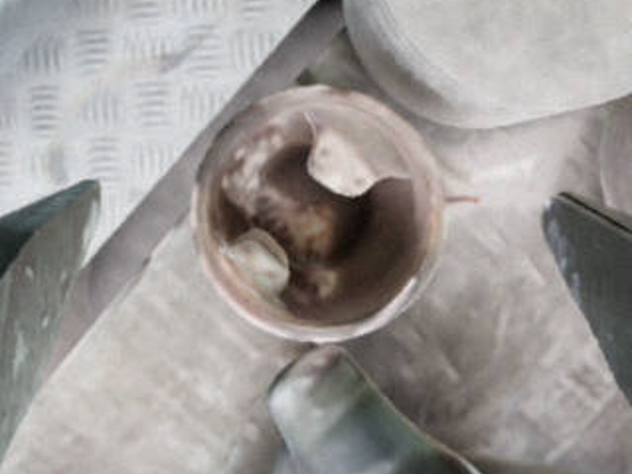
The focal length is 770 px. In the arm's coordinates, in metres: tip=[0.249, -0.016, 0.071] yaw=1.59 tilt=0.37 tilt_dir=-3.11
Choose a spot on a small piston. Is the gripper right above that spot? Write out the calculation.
Small piston: pixel (295, 194)
Going straight down, the gripper lands at: (305, 187)
Error right in the image ~ -0.002 m
Error up in the image ~ -0.002 m
Image right, in the arm's axes = (cos(yaw), sin(yaw)) = (cos(1.59), sin(1.59)) = (-0.019, 1.000)
Image up, in the arm's axes = (-sin(yaw), cos(yaw)) = (-1.000, -0.019)
Move = error right * image right + error up * image up = -0.002 * (-0.019, 1.000) + (-0.002) * (-1.000, -0.019) = (0.002, -0.002) m
Target = tip + move = (0.249, -0.016) + (0.002, -0.002) = (0.251, -0.018) m
Distance to move = sqrt(0.002**2 + (-0.002)**2) = 0.003 m
Lined up (within 0.02 m)? 0.003 < 0.02, so yes
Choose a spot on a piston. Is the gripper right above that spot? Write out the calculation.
Piston: pixel (478, 2)
Going straight down, the gripper lands at: (305, 187)
Error right in the image ~ 0.033 m
Error up in the image ~ 0.040 m
Image right, in the arm's axes = (cos(yaw), sin(yaw)) = (cos(1.59), sin(1.59)) = (-0.019, 1.000)
Image up, in the arm's axes = (-sin(yaw), cos(yaw)) = (-1.000, -0.019)
Move = error right * image right + error up * image up = 0.033 * (-0.019, 1.000) + 0.040 * (-1.000, -0.019) = (-0.041, 0.032) m
Target = tip + move = (0.249, -0.016) + (-0.041, 0.032) = (0.208, 0.016) m
Distance to move = sqrt((-0.041)**2 + 0.032**2) = 0.052 m
Lined up (within 0.02 m)? 0.052 >= 0.02, so no
